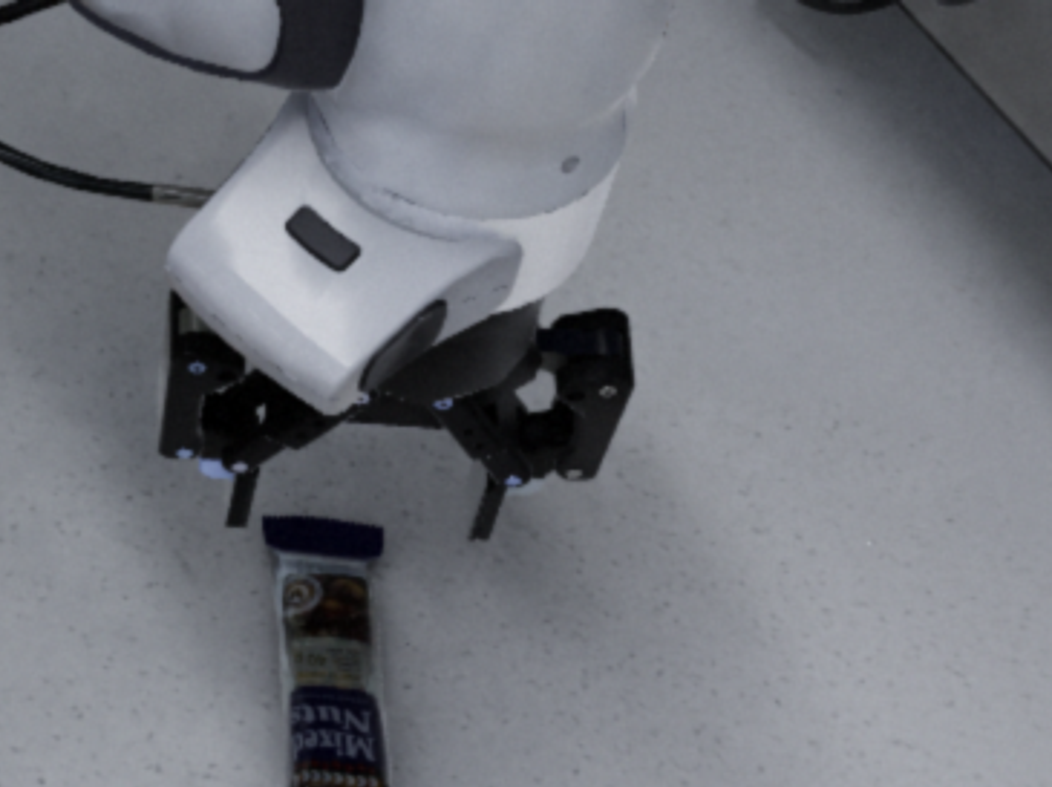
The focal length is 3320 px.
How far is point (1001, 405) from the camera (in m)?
1.35
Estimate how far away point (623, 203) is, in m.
1.41
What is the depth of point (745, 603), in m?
1.24
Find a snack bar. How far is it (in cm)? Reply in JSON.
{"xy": [341, 722], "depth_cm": 114.1}
